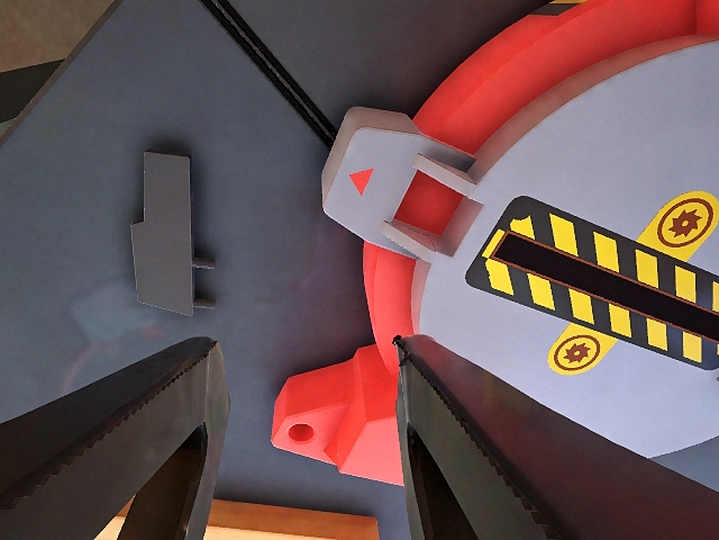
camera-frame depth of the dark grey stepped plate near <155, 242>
Approx. 167mm

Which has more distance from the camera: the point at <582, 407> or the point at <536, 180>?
The point at <582, 407>

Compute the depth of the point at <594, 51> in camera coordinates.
Approx. 126mm

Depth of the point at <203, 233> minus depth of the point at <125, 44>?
Approx. 33mm

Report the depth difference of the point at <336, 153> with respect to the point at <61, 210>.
Approx. -21mm

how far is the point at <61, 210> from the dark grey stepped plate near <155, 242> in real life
Approx. 35mm

